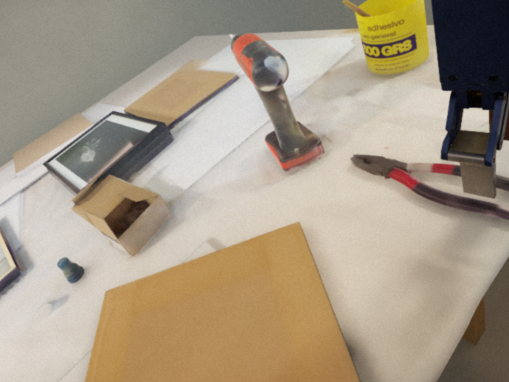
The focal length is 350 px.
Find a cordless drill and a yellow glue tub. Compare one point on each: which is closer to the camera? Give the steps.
Cordless drill: pixel (257, 59), depth ≈ 40.1 cm
Yellow glue tub: pixel (397, 19), depth ≈ 52.6 cm
Comparison: 40.1 < 52.6
Closer to the camera: cordless drill
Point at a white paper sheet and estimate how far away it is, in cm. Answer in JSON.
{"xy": [215, 141], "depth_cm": 65.3}
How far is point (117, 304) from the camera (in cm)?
42.3
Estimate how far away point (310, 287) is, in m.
0.34
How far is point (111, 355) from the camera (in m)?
0.37
